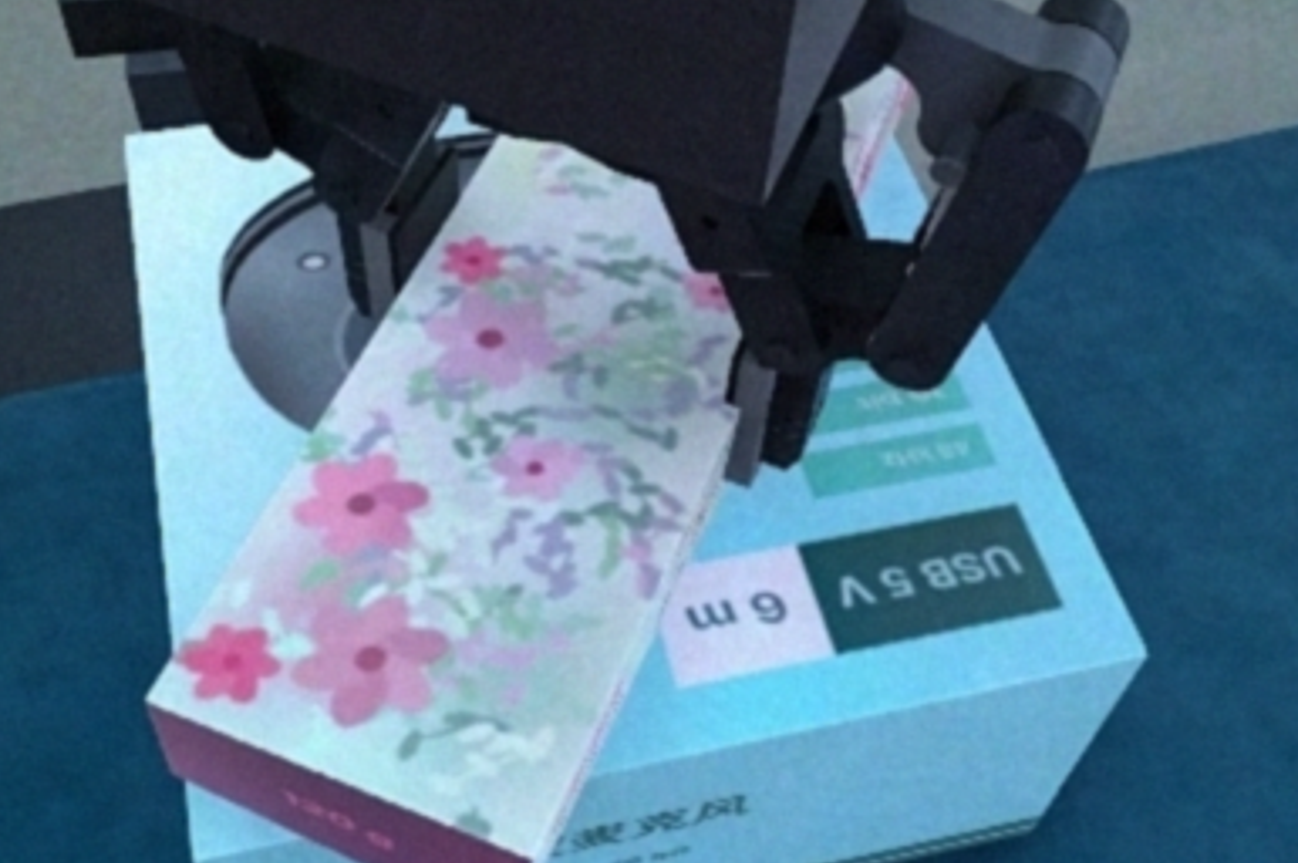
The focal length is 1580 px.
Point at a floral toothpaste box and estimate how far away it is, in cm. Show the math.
Pixel: (527, 429)
Edges: (314, 432), (669, 603)
Apparent span = sqrt((669 - 314)^2 + (603 - 432)^2) = 394 px
Physical span ≈ 6.1 cm
Depth = focal length * physical span / apparent span = 1580 * 6.1 / 394 = 24.5 cm
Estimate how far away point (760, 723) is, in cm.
27.1
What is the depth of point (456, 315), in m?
0.261
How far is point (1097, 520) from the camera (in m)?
0.406
